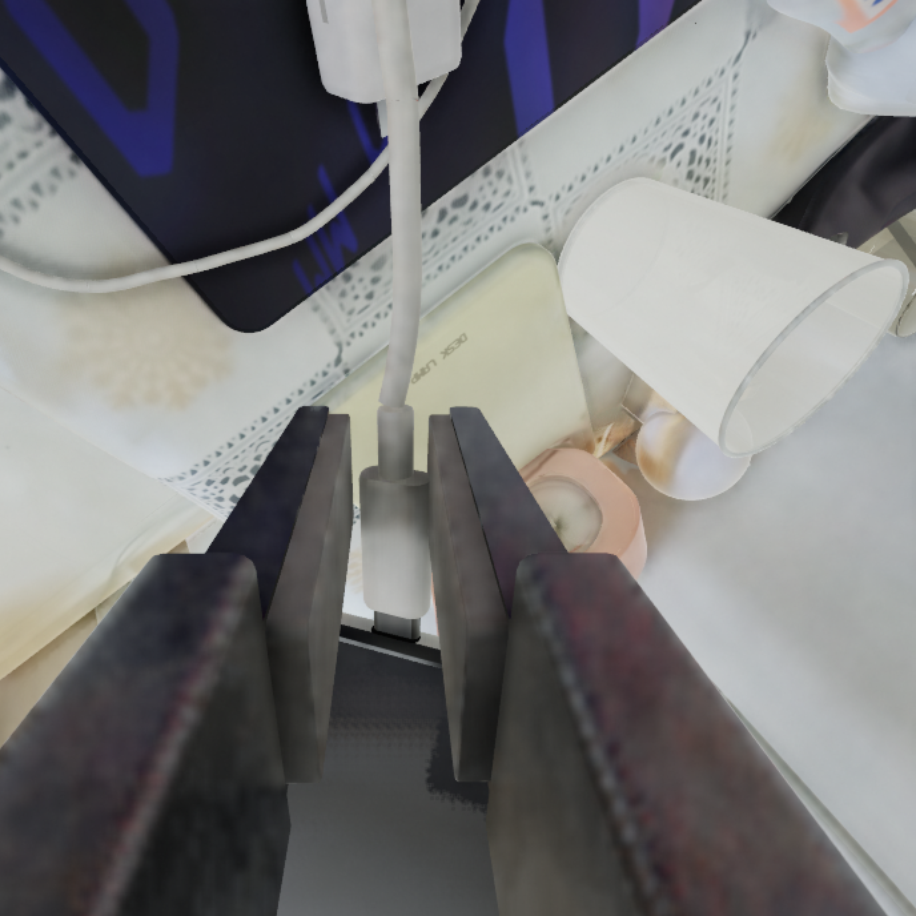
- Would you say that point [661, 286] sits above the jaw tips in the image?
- Yep.
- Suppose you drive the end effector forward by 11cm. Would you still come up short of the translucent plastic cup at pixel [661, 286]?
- yep
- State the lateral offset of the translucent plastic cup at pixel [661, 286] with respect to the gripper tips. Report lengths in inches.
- It's 4.3in to the right.
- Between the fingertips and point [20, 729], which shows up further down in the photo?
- Point [20, 729] is further down in the photo.
